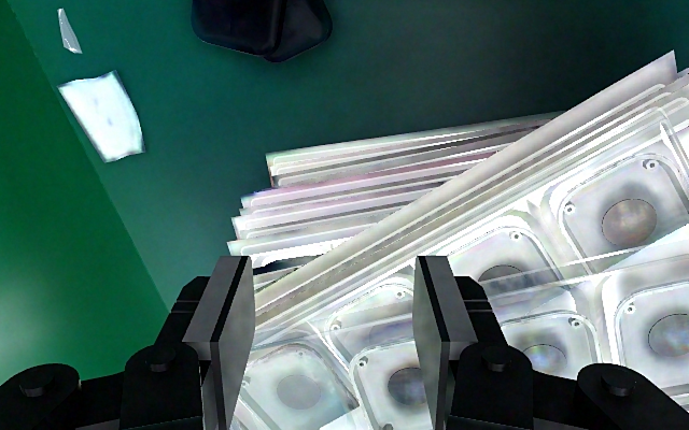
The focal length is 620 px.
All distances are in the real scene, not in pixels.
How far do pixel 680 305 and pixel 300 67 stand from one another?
0.705 ft

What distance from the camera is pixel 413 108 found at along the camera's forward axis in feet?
1.092

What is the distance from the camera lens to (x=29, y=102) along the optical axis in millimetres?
339

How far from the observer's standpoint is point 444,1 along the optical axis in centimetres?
31.0

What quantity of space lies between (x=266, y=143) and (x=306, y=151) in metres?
0.022

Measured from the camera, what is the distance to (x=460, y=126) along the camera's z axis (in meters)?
0.336

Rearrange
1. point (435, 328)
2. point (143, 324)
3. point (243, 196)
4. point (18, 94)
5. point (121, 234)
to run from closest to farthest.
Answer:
point (435, 328) < point (243, 196) < point (18, 94) < point (121, 234) < point (143, 324)

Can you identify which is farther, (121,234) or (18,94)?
(121,234)

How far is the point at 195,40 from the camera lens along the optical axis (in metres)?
0.319

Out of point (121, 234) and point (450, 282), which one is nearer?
point (450, 282)

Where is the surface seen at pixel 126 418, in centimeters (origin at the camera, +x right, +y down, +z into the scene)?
(-3.2, 3.0, 9.1)

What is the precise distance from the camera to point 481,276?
19.4cm

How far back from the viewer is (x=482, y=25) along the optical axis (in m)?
0.315

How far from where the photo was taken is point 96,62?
32.4 centimetres

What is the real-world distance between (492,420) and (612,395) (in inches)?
0.81

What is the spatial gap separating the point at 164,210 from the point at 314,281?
0.518 ft

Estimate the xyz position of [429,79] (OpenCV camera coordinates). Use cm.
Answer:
(4.5, -7.2, 32.6)
